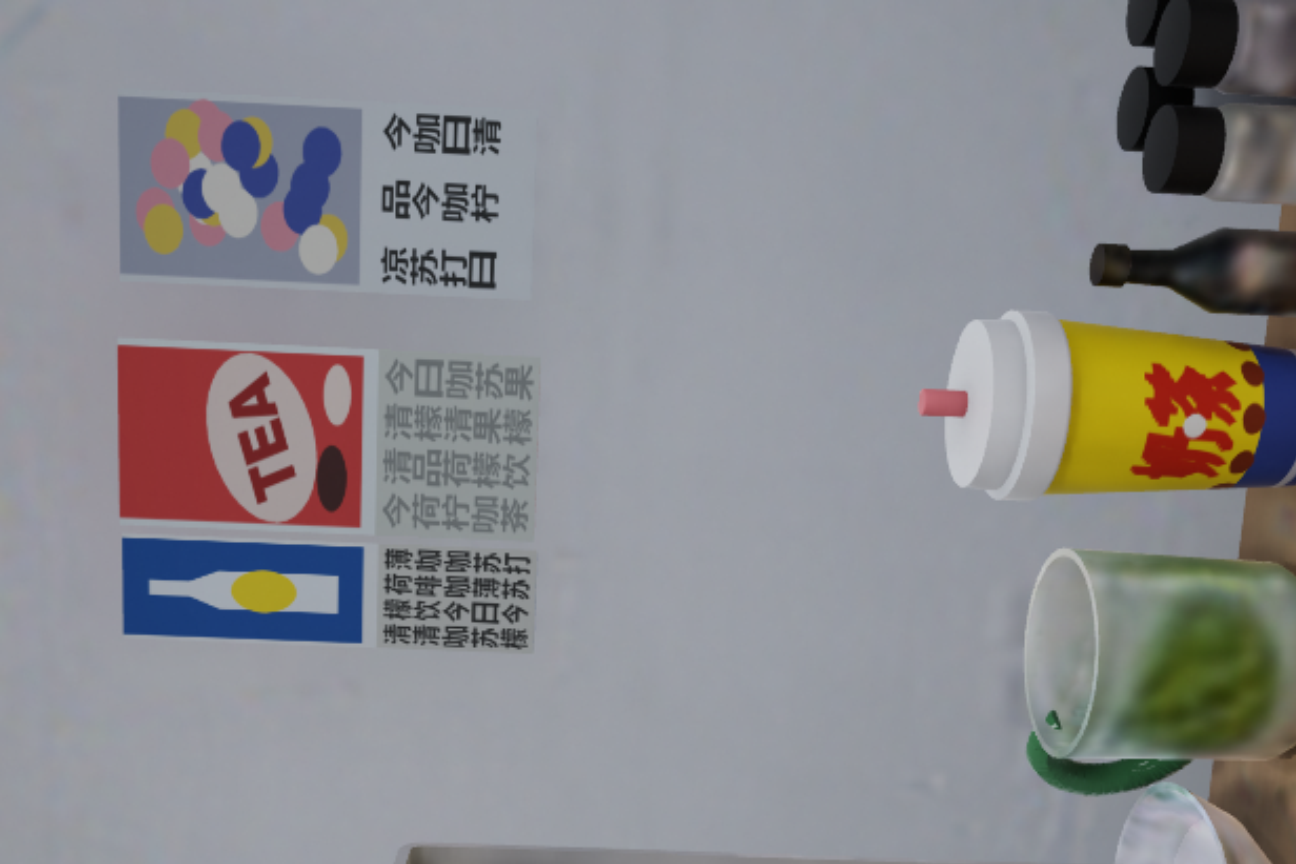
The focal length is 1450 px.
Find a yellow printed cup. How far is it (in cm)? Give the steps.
Position in the image: (1143, 385)
Edges: (1184, 489), (1199, 338)
Apparent size = √((1199 - 1184)² + (489 - 338)²) = 152 px
Actual size ≈ 6.6 cm
Distance = focal length × actual size / apparent size = 1450 × 6.6 / 152 = 63.0 cm
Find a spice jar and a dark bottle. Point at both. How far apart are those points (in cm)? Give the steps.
Spice jar: pixel (1210, 148), depth ≈ 59.9 cm
Dark bottle: pixel (1284, 282), depth ≈ 60.9 cm
Offset across the image ≈ 6.4 cm
Depth offset = 60.9 - 59.9 = 1.0 cm
Distance = √(offset across the image² + depth offset²) = √(6.4² + 1.0²) = 6.5 cm
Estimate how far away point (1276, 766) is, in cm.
66.1
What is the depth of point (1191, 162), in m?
0.601
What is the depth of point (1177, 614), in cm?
61.5
